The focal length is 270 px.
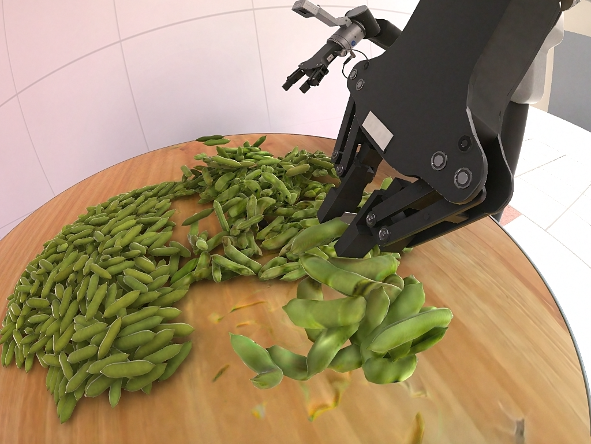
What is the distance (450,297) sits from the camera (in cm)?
21.7

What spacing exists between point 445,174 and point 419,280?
8.13 inches

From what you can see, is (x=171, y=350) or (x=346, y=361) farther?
(x=171, y=350)

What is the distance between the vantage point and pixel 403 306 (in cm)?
10.5

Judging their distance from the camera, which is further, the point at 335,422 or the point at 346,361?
the point at 335,422

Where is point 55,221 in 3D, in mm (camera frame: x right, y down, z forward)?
(-571, -2, 453)

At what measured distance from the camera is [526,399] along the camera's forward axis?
0.118 metres

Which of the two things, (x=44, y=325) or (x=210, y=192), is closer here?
(x=44, y=325)

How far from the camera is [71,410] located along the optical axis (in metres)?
0.136

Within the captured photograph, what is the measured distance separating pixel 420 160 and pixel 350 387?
0.554 ft

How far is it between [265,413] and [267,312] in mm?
95

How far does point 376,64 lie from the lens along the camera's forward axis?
96mm

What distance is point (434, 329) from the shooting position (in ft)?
0.324

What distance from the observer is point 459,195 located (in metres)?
0.061

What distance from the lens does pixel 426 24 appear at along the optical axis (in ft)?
0.226

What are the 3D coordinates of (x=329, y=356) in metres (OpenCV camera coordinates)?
(0.014, 0.054, 0.097)

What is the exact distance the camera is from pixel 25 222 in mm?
488

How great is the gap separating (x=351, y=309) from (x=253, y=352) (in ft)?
0.148

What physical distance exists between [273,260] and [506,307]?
9.66 inches

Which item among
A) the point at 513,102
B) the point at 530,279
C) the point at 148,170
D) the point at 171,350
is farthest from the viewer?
the point at 148,170

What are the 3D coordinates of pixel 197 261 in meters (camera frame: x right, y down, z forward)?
(-0.114, 0.045, 0.293)

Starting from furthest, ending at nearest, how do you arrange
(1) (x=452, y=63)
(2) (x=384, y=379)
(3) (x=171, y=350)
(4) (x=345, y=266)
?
1. (3) (x=171, y=350)
2. (4) (x=345, y=266)
3. (2) (x=384, y=379)
4. (1) (x=452, y=63)

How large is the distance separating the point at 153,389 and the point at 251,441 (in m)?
0.095
